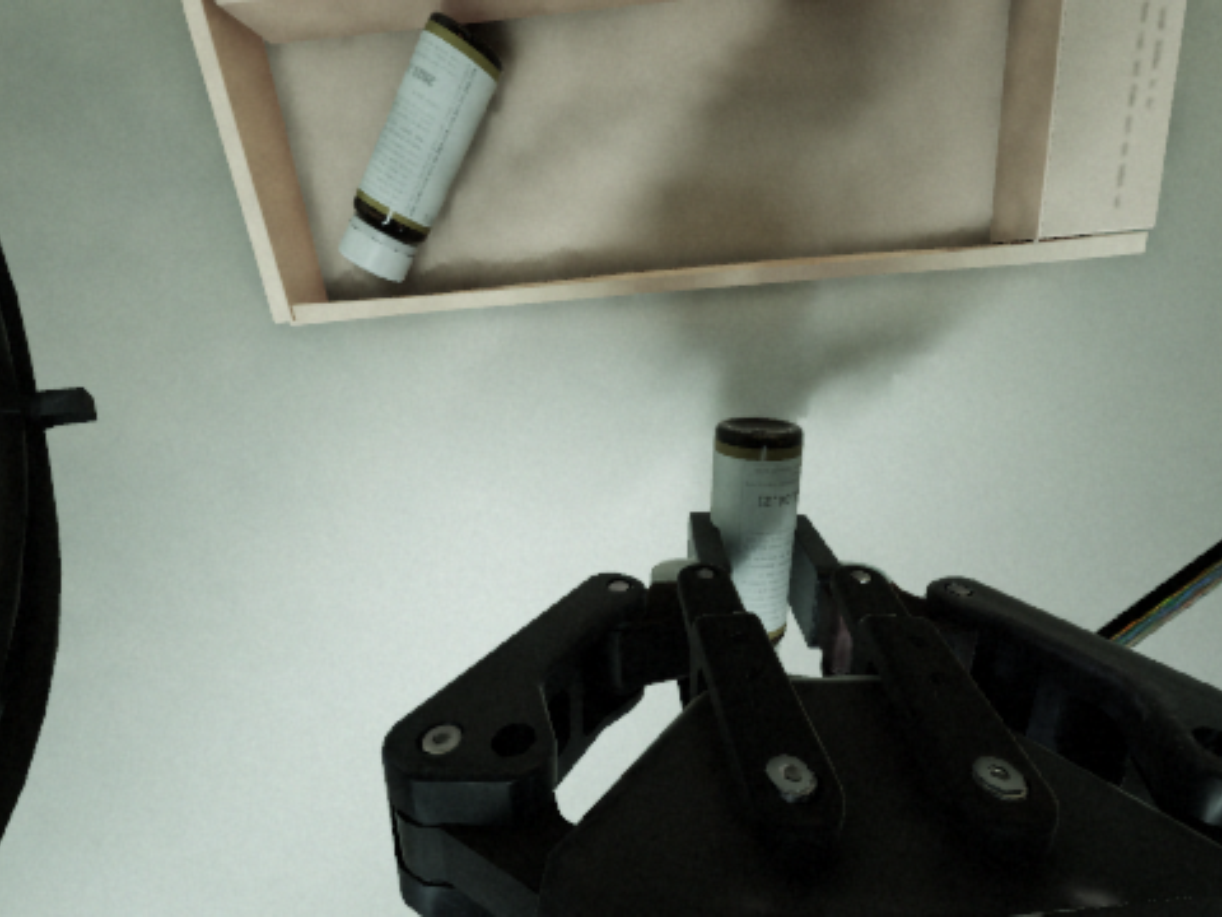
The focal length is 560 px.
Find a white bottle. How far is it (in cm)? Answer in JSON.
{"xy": [411, 174], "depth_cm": 17.4}
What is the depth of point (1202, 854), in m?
0.06
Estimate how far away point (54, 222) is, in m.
0.20
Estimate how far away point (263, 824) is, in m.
0.29
